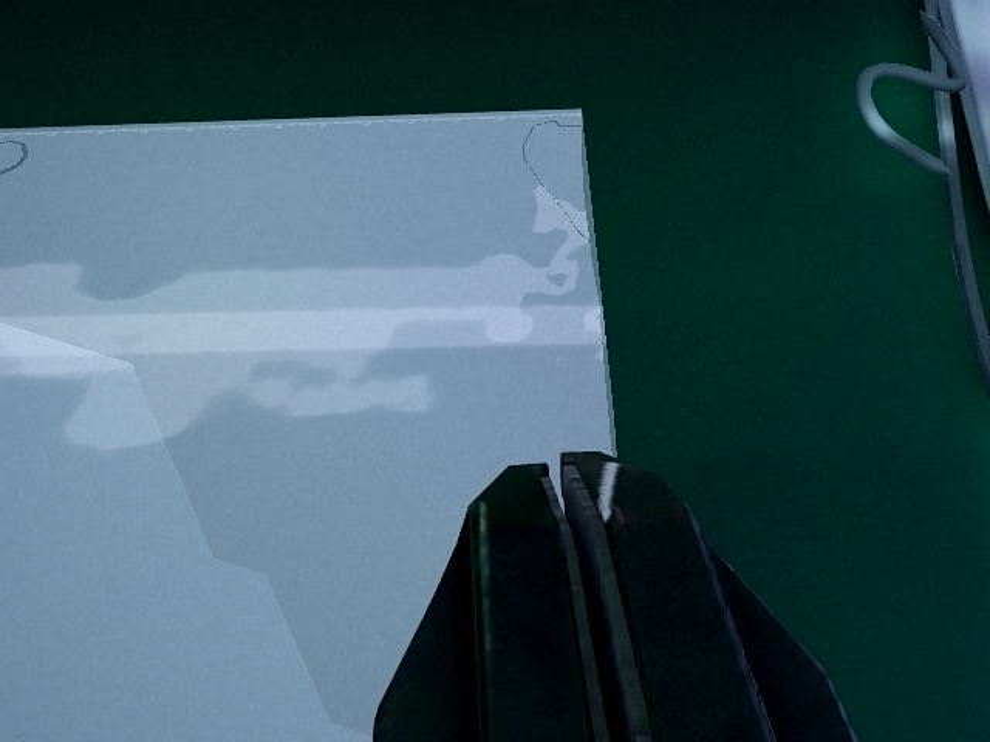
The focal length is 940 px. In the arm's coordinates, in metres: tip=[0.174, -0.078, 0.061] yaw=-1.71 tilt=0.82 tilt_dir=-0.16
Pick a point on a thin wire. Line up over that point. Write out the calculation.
Thin wire: pixel (939, 101)
Spot straight below the gripper: (536, 534)
Error right in the image ≈ 0.079 m
Error up in the image ≈ 0.080 m
Image right, in the arm's axes = (cos(yaw), sin(yaw)) = (cos(-1.71), sin(-1.71)) = (-0.139, -0.990)
Image up, in the arm's axes = (-sin(yaw), cos(yaw)) = (0.990, -0.139)
Move = error right × image right + error up × image up = 0.079 × (-0.139, -0.990) + 0.080 × (0.990, -0.139) = (0.068, -0.089) m
New position = tip + move = (0.174, -0.078) + (0.068, -0.089) = (0.242, -0.167) m
Length of the move = √(0.068² + (-0.089)²) = 0.112 m
Already lined up (within 0.02 m)? 0.112 ≥ 0.02, so no
